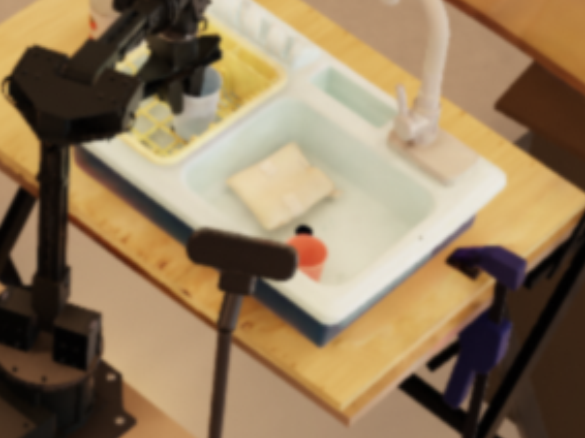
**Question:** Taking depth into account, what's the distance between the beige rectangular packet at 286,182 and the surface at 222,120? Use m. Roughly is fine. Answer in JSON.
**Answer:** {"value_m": 0.1}

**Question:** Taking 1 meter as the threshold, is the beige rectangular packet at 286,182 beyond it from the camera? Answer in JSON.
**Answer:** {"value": true}

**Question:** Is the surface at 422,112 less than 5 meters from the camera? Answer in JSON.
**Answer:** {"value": true}

